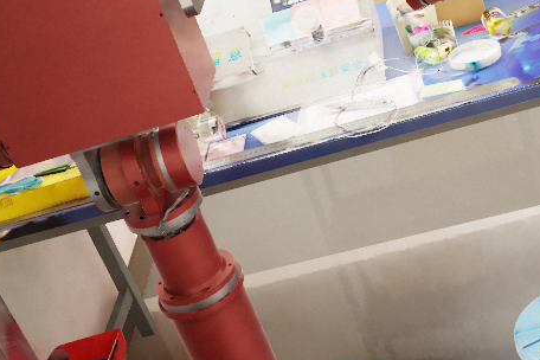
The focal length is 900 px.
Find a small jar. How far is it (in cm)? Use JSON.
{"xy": [496, 23], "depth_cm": 180.5}
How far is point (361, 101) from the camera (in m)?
1.715
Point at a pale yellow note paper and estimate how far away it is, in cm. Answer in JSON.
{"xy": [448, 87], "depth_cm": 168.6}
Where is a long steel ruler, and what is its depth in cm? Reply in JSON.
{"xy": [507, 83], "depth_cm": 162.7}
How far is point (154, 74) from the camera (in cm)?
121.6
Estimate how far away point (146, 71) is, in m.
1.214
